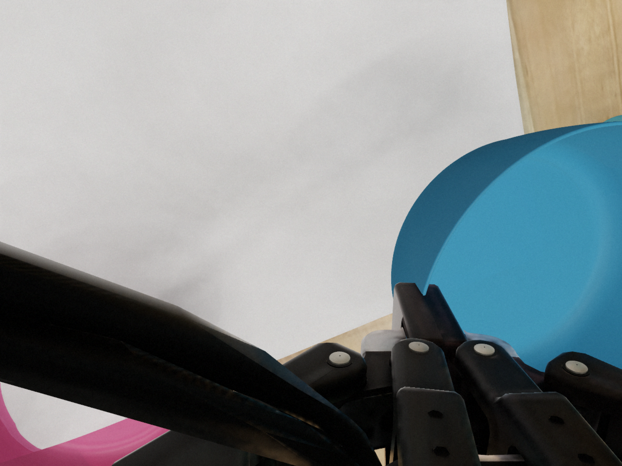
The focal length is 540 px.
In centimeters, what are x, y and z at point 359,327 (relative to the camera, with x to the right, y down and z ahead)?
(2.7, 5.2, 29.9)

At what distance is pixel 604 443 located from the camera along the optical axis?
0.09m

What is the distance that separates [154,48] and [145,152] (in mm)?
44

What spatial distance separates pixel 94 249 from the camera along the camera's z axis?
0.24m

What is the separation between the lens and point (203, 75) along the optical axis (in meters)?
0.23

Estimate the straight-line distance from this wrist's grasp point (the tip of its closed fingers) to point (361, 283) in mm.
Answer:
110

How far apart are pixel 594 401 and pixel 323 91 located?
180 millimetres

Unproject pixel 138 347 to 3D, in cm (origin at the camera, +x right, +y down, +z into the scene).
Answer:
(-1.2, 0.8, 3.9)

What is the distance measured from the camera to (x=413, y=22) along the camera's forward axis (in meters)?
0.24

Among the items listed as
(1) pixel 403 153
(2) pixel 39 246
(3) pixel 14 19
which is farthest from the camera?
(1) pixel 403 153

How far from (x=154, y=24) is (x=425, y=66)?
12.2cm

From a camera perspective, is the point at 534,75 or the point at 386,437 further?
the point at 534,75

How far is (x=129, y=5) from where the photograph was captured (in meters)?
0.22

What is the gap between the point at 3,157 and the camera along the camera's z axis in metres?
0.22

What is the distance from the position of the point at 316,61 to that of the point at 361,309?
126 mm

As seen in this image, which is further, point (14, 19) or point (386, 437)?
point (14, 19)

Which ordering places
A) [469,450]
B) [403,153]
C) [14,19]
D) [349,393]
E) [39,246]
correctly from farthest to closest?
[403,153] > [39,246] > [14,19] > [349,393] > [469,450]

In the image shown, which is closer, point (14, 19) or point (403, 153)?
point (14, 19)

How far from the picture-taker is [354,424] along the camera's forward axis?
7.0 centimetres

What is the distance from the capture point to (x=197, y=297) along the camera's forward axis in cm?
25.8

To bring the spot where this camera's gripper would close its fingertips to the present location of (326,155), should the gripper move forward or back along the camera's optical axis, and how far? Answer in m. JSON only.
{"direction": "forward", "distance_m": 0.091}

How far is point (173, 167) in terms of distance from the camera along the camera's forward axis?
9.45 inches

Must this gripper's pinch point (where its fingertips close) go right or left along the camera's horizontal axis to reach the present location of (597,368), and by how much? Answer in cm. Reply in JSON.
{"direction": "right", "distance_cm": 3.0}

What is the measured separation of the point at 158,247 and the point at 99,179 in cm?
3.9

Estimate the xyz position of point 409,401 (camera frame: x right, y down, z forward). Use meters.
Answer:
(0.017, 0.030, 0.094)

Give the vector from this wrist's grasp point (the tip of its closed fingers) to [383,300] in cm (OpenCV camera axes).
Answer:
(0.6, 1.1, 11.6)

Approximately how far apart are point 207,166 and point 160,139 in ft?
0.08
